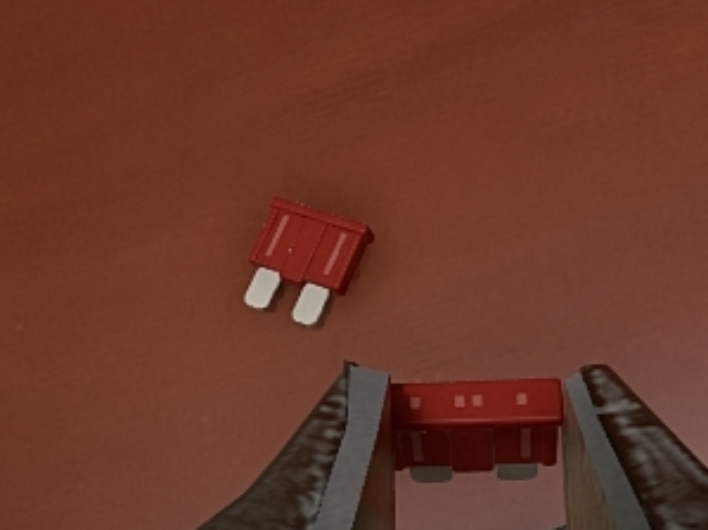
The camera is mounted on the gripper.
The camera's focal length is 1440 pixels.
The camera's distance to the spot at column 93, row 259 comes out to 0.265 m.
The depth of the red fuse located at column 422, row 436 is 0.151 m.
The range from the camera to the spot at column 365, row 98 is 0.262 m.
From the viewpoint of this photo, the spot at column 245, row 256 is 0.256 m away.
The spot at column 363, row 346 has a depth from the camera of 0.243 m.
The straight-line distance between the spot at column 235, row 455 and the red fuse located at column 422, row 436 is 0.095 m.
Between the spot at column 245, row 256 and the spot at column 363, row 346, the distance is 0.029 m.
The range from the camera to the spot at column 235, row 455 is 0.242 m.
